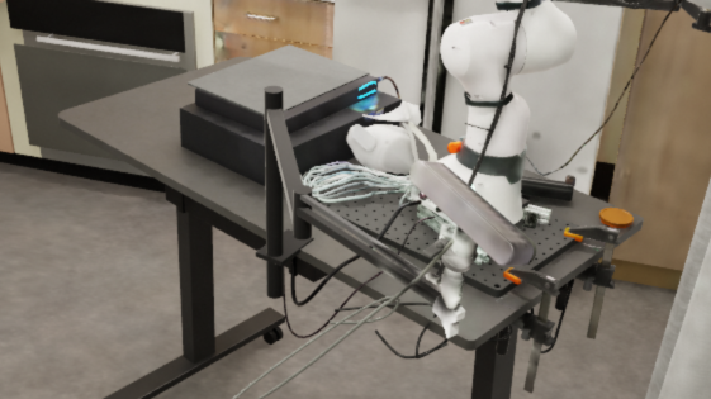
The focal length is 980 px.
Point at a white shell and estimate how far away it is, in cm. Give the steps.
Pixel: (384, 141)
Opposite edges: (354, 155), (420, 131)
Apparent span = sqrt((420 - 354)**2 + (155 - 131)**2) = 70 px
Physical span ~ 15.8 cm
Depth = focal length * physical span / apparent span = 980 * 15.8 / 70 = 221.2 cm
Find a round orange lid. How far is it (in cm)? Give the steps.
Pixel: (620, 214)
Opposite edges: (599, 217), (633, 217)
Apparent span = 633 - 599 = 34 px
Physical span ~ 7.2 cm
Depth = focal length * physical span / apparent span = 980 * 7.2 / 34 = 207.5 cm
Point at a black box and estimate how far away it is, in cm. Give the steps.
Pixel: (217, 137)
Opposite edges: (215, 162), (234, 121)
Apparent span = sqrt((234 - 215)**2 + (162 - 121)**2) = 45 px
Physical span ~ 10.0 cm
Depth = focal length * physical span / apparent span = 980 * 10.0 / 45 = 217.8 cm
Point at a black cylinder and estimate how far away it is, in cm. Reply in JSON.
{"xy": [544, 190], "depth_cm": 203.6}
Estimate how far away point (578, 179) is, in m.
3.028
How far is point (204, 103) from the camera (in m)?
2.096
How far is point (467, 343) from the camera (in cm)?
162.3
